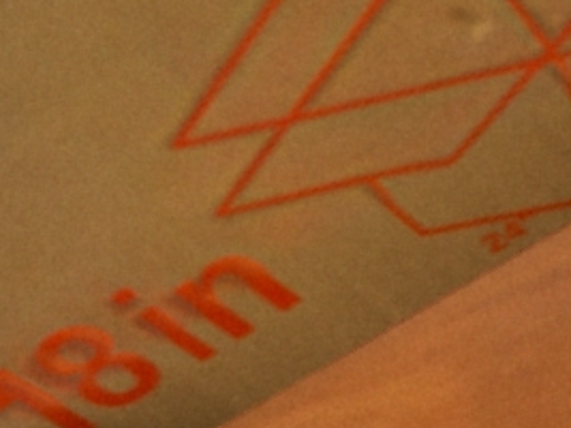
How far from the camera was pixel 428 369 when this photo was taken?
0.284 meters

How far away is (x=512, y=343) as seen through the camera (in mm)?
273

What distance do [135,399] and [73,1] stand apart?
0.124 m

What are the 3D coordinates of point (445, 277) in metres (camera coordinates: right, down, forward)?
(0.038, 0.015, 0.331)

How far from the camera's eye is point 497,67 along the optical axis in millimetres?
286

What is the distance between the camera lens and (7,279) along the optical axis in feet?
1.051

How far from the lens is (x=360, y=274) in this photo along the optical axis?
32.8 cm

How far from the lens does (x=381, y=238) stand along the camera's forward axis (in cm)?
32.0

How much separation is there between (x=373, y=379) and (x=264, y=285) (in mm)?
47

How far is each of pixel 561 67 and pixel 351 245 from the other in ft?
0.212

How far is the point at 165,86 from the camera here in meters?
0.284

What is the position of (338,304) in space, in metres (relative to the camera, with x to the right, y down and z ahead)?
(0.013, 0.022, 0.335)

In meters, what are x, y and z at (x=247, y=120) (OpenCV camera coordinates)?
(-0.008, -0.019, 0.291)

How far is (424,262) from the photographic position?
326 millimetres

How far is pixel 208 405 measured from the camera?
1.179 ft
